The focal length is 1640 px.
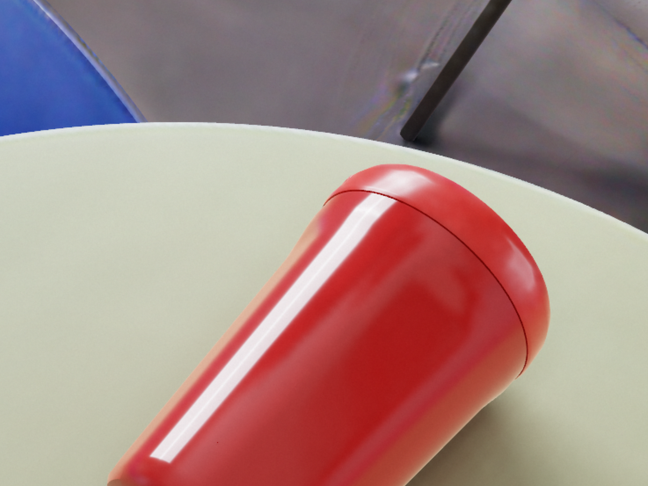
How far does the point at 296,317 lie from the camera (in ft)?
1.623

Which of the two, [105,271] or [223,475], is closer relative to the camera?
[223,475]

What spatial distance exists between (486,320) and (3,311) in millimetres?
191

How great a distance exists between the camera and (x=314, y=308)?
19.51 inches

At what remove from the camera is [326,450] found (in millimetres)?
480

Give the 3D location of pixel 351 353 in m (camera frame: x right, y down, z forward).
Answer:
(0.008, 0.033, 0.489)

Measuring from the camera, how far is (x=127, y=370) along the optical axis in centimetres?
58.0

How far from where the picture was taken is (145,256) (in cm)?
61.7

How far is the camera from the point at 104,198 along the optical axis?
638 millimetres

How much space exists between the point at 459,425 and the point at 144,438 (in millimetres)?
99

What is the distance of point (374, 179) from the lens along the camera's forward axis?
0.526 metres

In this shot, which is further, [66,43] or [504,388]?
[66,43]

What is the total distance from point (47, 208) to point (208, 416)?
0.599 feet

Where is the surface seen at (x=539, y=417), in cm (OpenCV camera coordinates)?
(7.5, 6.1, 56.8)

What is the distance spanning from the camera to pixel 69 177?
2.118ft

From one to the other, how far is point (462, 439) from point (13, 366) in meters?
0.160

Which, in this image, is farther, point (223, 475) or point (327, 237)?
point (327, 237)
